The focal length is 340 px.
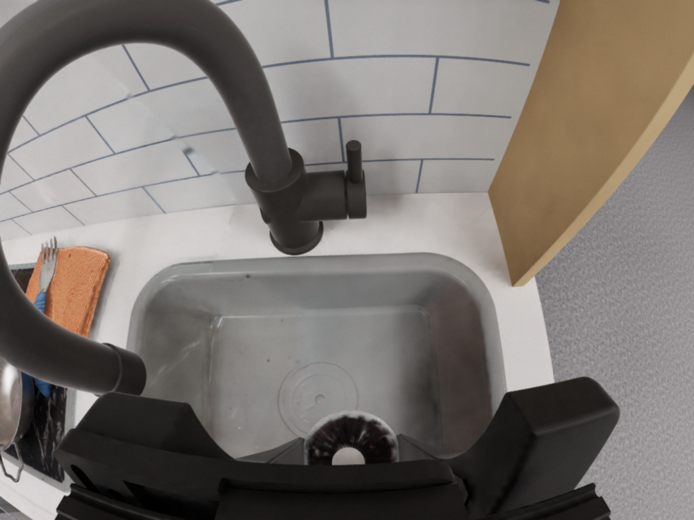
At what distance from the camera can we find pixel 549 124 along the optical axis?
0.440 feet

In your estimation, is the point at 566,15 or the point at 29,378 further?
the point at 29,378

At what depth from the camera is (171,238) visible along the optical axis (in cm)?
23.1

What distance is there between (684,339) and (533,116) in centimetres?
125.9

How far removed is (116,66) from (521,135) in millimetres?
223

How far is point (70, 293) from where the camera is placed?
202 millimetres

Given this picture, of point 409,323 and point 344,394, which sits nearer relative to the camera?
point 344,394

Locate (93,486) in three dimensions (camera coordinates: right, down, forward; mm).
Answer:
(-44, 39, 36)

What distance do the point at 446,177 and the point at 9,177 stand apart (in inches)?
13.81

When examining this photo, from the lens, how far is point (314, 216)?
0.18m

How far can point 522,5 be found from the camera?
0.338 feet

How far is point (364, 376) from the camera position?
24.2 cm

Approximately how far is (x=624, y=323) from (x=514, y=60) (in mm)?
1047

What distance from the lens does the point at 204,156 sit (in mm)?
190

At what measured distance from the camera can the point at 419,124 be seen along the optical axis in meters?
0.17

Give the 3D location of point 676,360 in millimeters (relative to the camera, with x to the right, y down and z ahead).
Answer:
(1090, 333, 690)

